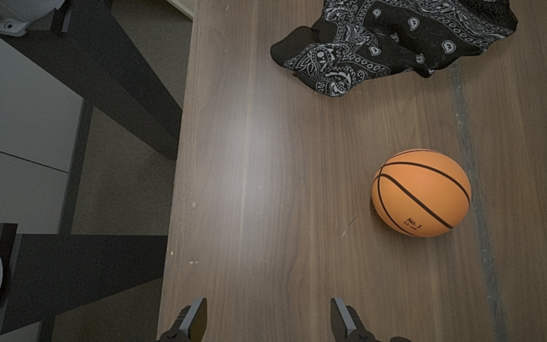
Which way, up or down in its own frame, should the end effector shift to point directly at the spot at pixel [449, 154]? up
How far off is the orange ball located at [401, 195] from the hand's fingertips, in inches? about 9 in
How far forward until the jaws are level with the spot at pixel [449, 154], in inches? about 10 in
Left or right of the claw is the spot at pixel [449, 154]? right
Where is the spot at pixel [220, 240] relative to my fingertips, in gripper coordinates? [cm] left 8 cm, down 2 cm, forward 22 cm
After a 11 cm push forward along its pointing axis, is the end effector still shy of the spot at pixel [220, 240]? yep
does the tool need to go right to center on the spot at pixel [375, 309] yep
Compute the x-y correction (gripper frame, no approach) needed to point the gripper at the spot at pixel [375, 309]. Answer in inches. right 6 in, down 4 in
